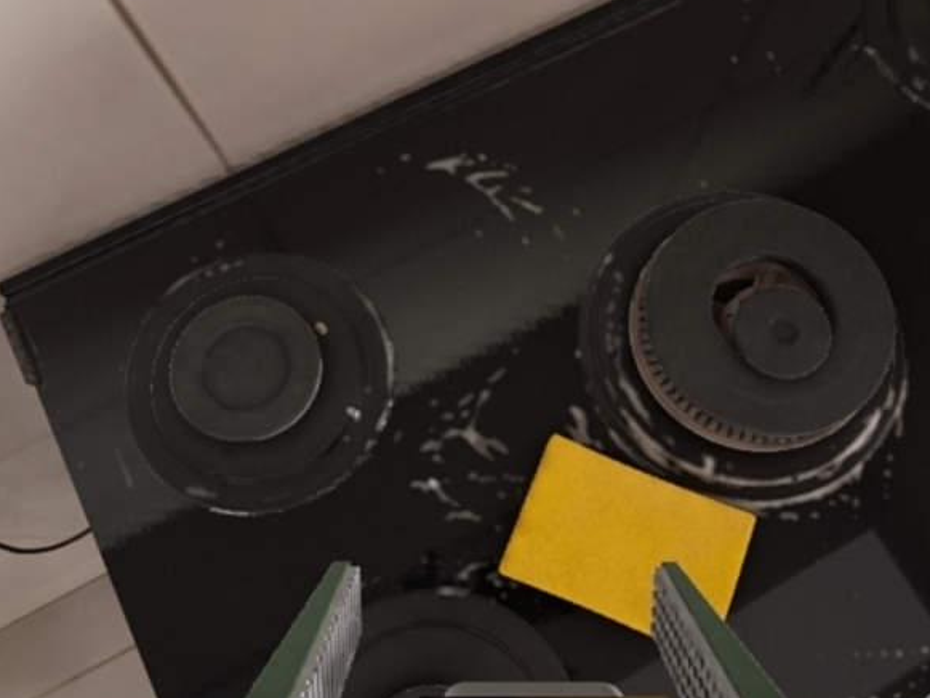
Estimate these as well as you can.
> fingertips to the large black burner ring at (756, 404) under 40 centimetres?
Options: No | Yes
Yes
> sideways + vertical offset from gripper axis to the black burner cap at (258, 344)
Options: 13.3 centimetres to the right and 5.2 centimetres up | 13.3 centimetres to the left and 5.2 centimetres up | 13.3 centimetres to the right and 5.2 centimetres down | 13.3 centimetres to the left and 5.2 centimetres down
13.3 centimetres to the left and 5.2 centimetres up
> Before approaching point (148, 100), how far must I move horizontally and vertically to be lined up?
Options: 18.3 centimetres to the left and 18.2 centimetres up | 18.3 centimetres to the left and 18.2 centimetres down | 18.3 centimetres to the right and 18.2 centimetres up | 18.3 centimetres to the right and 18.2 centimetres down
18.3 centimetres to the left and 18.2 centimetres up
> What is the Euclidean distance from the gripper fingertips to the yellow sponge at (612, 527)?
Options: 32.5 centimetres | 66.9 centimetres | 15.7 centimetres
15.7 centimetres
